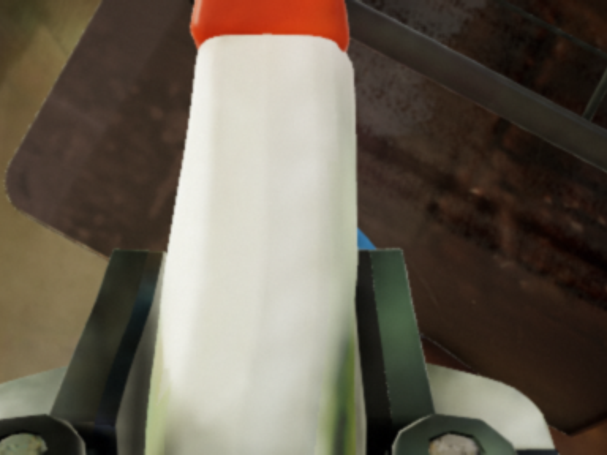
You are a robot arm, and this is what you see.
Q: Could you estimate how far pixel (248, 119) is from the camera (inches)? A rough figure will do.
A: 4 inches.
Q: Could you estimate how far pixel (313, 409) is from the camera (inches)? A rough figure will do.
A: 4 inches.
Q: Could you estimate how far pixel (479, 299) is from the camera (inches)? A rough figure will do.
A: 21 inches.
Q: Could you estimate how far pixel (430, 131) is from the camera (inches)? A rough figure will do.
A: 21 inches.
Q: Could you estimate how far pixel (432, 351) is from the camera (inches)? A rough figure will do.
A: 21 inches.
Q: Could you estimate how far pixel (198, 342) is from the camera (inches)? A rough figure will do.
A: 4 inches.
